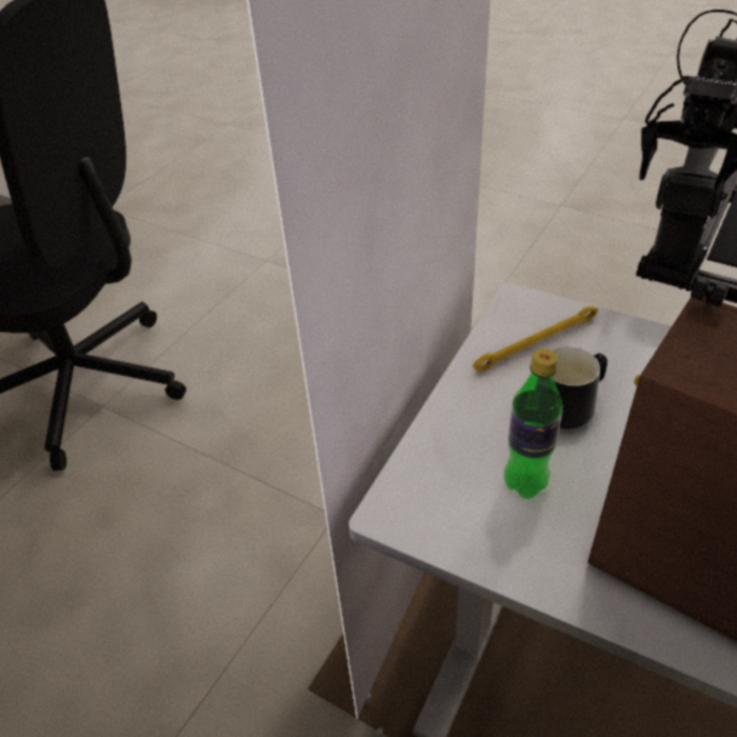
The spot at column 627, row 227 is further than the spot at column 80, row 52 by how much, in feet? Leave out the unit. 3.7
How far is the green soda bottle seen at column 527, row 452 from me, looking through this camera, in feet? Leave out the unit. 3.1
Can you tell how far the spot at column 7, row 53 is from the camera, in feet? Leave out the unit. 4.4
